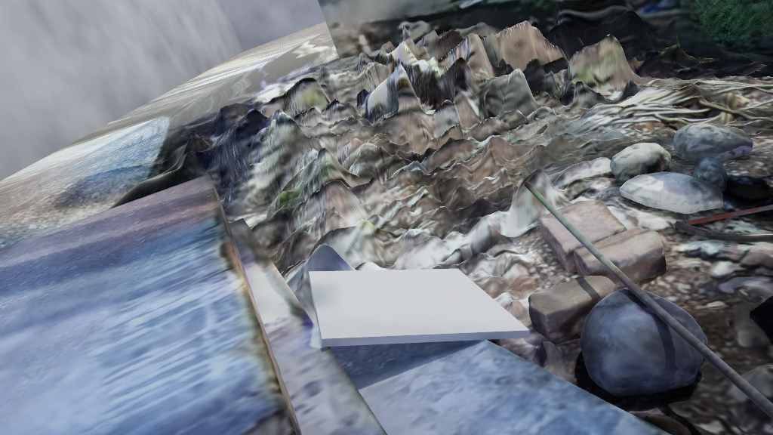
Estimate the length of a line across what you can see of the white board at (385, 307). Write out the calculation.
True size ≈ 23.7 cm
Endpoints: (314, 309), (501, 305)
Apparent size = √((501 − 314)² + (309 − 305)²) = 187 px
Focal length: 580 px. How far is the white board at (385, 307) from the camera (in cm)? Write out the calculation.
Depth = focal length × true size ÷ apparent size = 580 × 23.7 ÷ 187 = 73.5 cm
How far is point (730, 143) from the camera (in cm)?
93.9
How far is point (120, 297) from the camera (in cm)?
77.9
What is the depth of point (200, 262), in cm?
81.7
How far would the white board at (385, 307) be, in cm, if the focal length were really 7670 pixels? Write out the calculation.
Depth = focal length × true size ÷ apparent size = 7670 × 23.7 ÷ 187 = 972.1 cm
